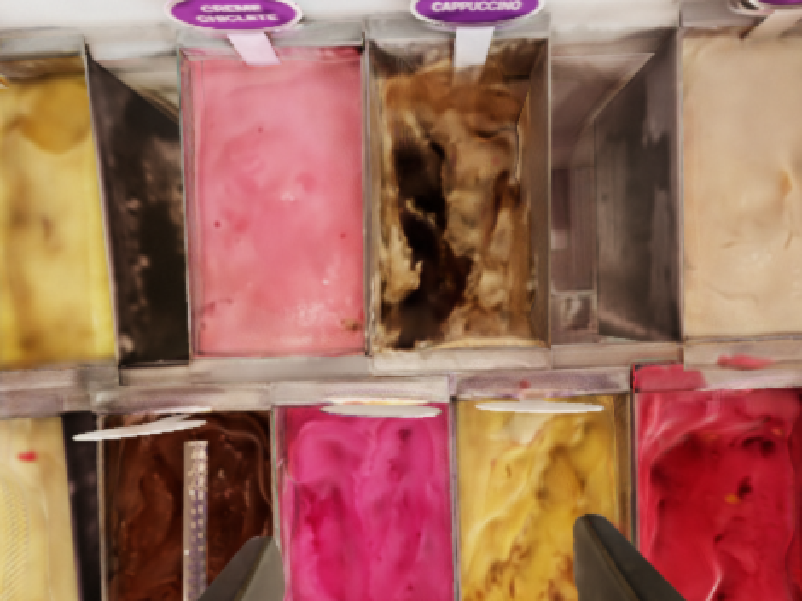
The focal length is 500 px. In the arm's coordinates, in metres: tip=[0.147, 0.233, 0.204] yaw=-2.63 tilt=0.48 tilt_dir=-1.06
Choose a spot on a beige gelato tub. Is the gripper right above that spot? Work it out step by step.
Beige gelato tub: pixel (784, 84)
Where the gripper would land: (419, 380)
Offset right in the picture ≈ 0.238 m
Offset up in the picture ≈ 0.174 m
Picture right, in the arm's axes = (cos(yaw), sin(yaw)) = (cos(-2.63), sin(-2.63)) = (-0.872, -0.490)
Picture up, in the arm's axes = (-sin(yaw), cos(yaw)) = (0.490, -0.872)
Move = offset right × picture right + offset up × picture up = 0.238 × (-0.872, -0.490) + 0.174 × (0.490, -0.872) = (-0.122, -0.268) m
Goal = tip + move = (0.147, 0.233) + (-0.122, -0.268) = (0.025, -0.035) m
Length of the move = √((-0.122)² + (-0.268)²) = 0.294 m
Lined up (within 0.02 m)? 0.294 ≥ 0.02, so no
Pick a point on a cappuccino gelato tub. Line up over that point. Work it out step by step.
Cappuccino gelato tub: pixel (425, 210)
Where the gripper would land: (419, 380)
Offset right in the picture ≈ 0.014 m
Offset up in the picture ≈ 0.138 m
Picture right, in the arm's axes = (cos(yaw), sin(yaw)) = (cos(-2.63), sin(-2.63)) = (-0.872, -0.490)
Picture up, in the arm's axes = (-sin(yaw), cos(yaw)) = (0.490, -0.872)
Move = offset right × picture right + offset up × picture up = 0.014 × (-0.872, -0.490) + 0.138 × (0.490, -0.872) = (0.055, -0.127) m
Goal = tip + move = (0.147, 0.233) + (0.055, -0.127) = (0.202, 0.106) m
Length of the move = √(0.055² + (-0.127)²) = 0.138 m
Lined up before moving (within 0.02 m)? 0.138 ≥ 0.02, so no
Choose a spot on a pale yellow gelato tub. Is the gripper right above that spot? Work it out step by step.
Pale yellow gelato tub: pixel (70, 193)
Where the gripper would land: (419, 380)
Offset right in the picture ≈ -0.226 m
Offset up in the picture ≈ 0.135 m
Picture right, in the arm's axes = (cos(yaw), sin(yaw)) = (cos(-2.63), sin(-2.63)) = (-0.872, -0.490)
Picture up, in the arm's axes = (-sin(yaw), cos(yaw)) = (0.490, -0.872)
Move = offset right × picture right + offset up × picture up = -0.226 × (-0.872, -0.490) + 0.135 × (0.490, -0.872) = (0.263, -0.007) m
Goal = tip + move = (0.147, 0.233) + (0.263, -0.007) = (0.410, 0.226) m
Length of the move = √(0.263² + (-0.007)²) = 0.263 m
Lined up (within 0.02 m)? 0.263 ≥ 0.02, so no
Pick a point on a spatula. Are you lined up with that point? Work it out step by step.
Spatula: pixel (191, 466)
Where the gripper would land: (419, 380)
Offset right in the picture ≈ -0.163 m
Offset up in the picture ≈ -0.056 m
Picture right, in the arm's axes = (cos(yaw), sin(yaw)) = (cos(-2.63), sin(-2.63)) = (-0.872, -0.490)
Picture up, in the arm's axes = (-sin(yaw), cos(yaw)) = (0.490, -0.872)
Move = offset right × picture right + offset up × picture up = -0.163 × (-0.872, -0.490) + (-0.056) × (0.490, -0.872) = (0.115, 0.129) m
Goal = tip + move = (0.147, 0.233) + (0.115, 0.129) = (0.262, 0.362) m
Length of the move = √(0.115² + 0.129²) = 0.173 m
Lined up (within 0.02 m)? 0.173 ≥ 0.02, so no
